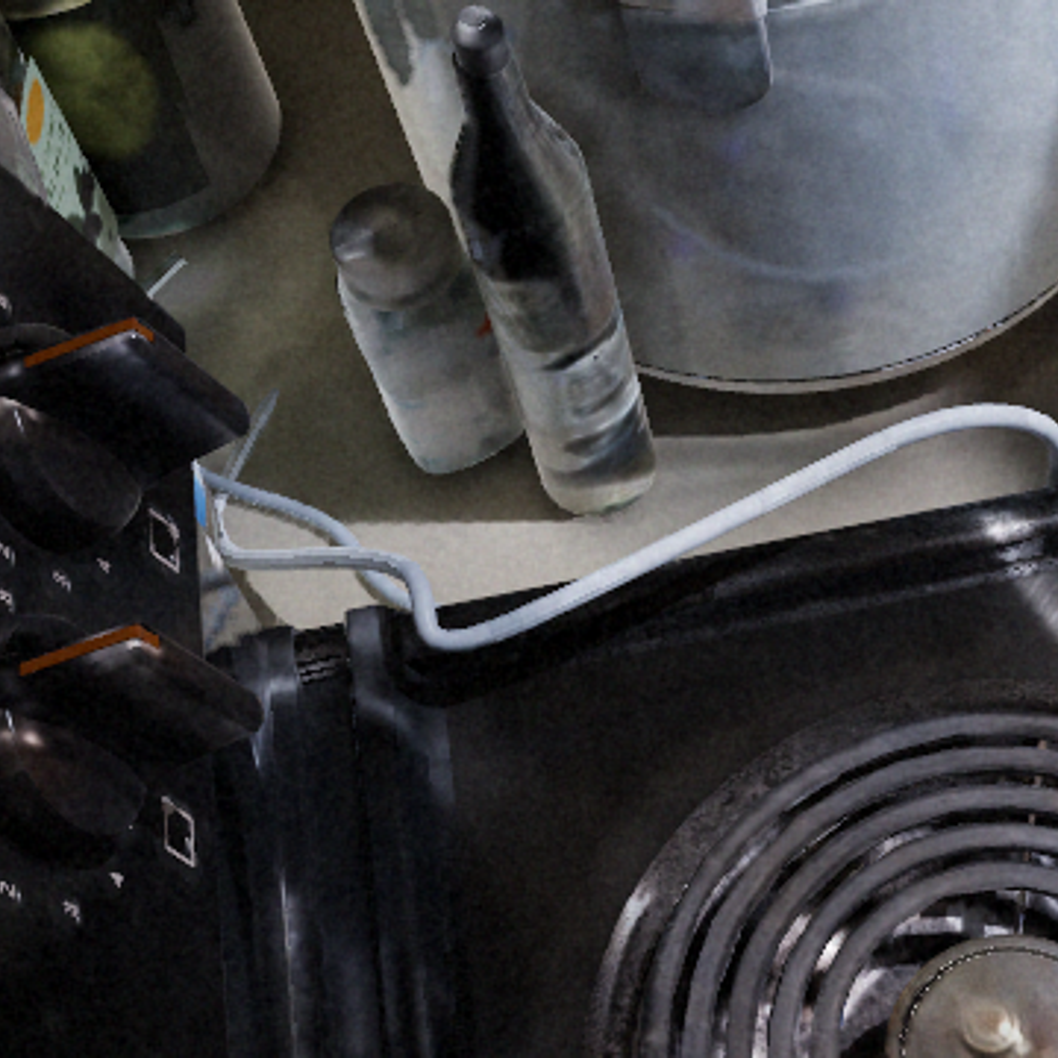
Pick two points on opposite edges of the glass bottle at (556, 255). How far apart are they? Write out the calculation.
Actual size ≈ 3.7 cm
Endpoints: (476, 276), (604, 244)
Apparent size = √((604 - 476)² + (276 - 244)²) = 132 px
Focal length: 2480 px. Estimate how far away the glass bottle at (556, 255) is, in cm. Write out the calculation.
Depth = focal length · actual size / apparent size = 2480 · 3.7 / 132 = 69.5 cm
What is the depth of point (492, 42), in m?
0.626
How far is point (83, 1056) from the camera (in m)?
0.455
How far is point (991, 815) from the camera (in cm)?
71.2
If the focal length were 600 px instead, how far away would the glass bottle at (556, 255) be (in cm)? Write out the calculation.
Depth = focal length · actual size / apparent size = 600 · 3.7 / 132 = 16.8 cm
